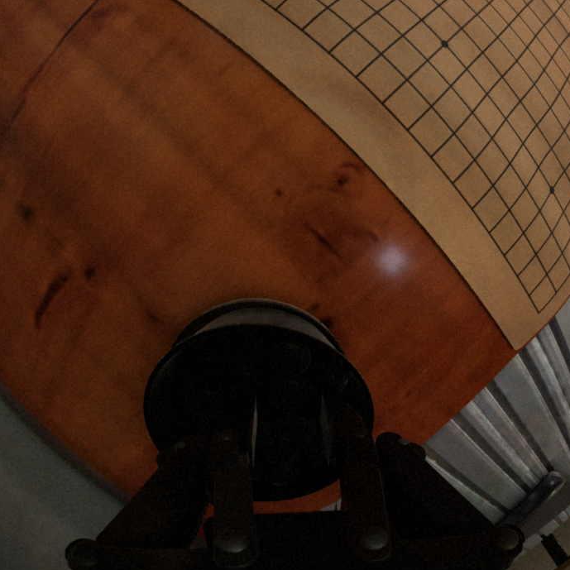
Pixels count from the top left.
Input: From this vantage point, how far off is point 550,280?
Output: 20.3cm
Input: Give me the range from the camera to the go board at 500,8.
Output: 14.8cm
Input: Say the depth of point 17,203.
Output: 18.6cm
